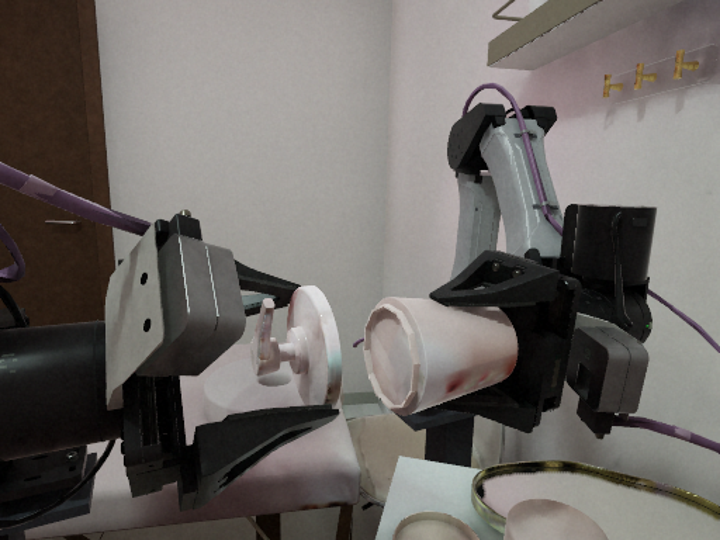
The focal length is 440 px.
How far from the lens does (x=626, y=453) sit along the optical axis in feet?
2.335

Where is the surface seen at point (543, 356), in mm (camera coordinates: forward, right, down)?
(311, 128, 60)

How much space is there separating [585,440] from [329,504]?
47.4cm

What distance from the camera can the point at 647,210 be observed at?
34.0 centimetres

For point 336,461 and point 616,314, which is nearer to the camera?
point 616,314

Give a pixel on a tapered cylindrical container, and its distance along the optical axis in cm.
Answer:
(471, 353), 27.8 cm

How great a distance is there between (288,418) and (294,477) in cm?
61.3

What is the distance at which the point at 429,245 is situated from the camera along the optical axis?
166.6 cm

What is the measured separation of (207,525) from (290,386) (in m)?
1.035

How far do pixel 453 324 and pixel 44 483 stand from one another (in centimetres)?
46.2

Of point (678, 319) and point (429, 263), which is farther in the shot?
point (429, 263)

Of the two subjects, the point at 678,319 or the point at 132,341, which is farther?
the point at 678,319

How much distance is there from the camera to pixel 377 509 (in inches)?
67.54

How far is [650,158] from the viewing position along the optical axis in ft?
2.170

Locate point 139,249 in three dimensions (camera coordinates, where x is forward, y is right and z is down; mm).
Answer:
(175, -87, -8)

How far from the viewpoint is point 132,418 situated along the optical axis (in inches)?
7.10

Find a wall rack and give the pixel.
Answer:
(630, 83)

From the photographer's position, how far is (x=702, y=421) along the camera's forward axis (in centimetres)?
58.2

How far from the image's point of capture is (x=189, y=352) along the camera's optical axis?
15.7cm
